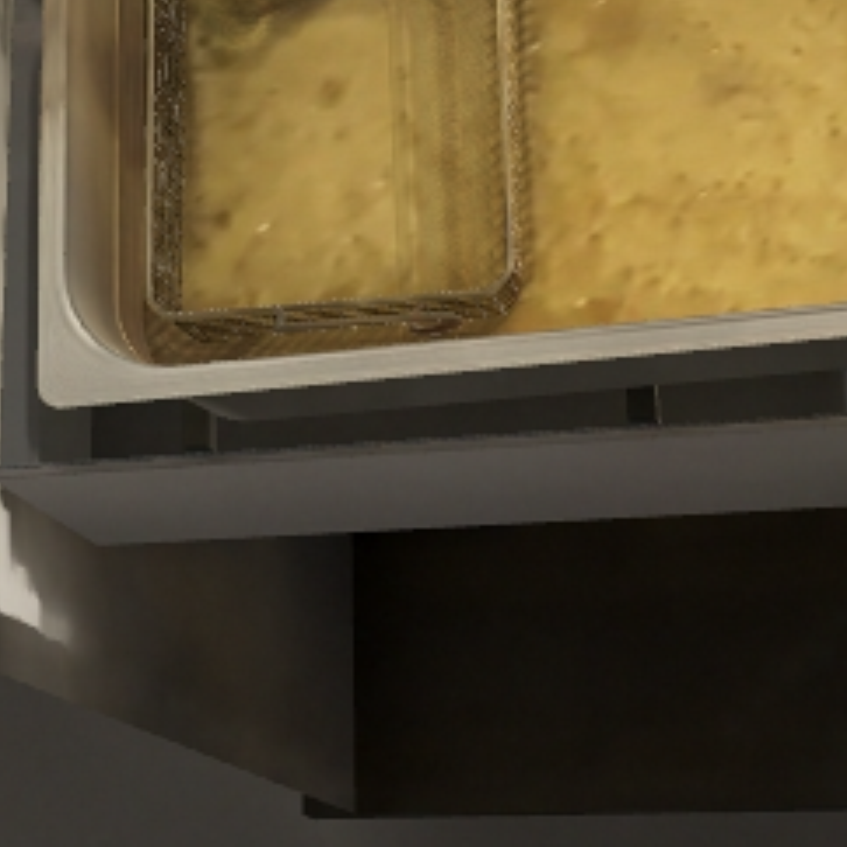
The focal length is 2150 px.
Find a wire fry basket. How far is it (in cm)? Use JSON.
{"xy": [432, 330], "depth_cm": 95.6}
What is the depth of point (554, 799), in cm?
190.7
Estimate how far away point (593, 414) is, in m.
1.141
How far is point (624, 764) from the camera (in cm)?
189.8
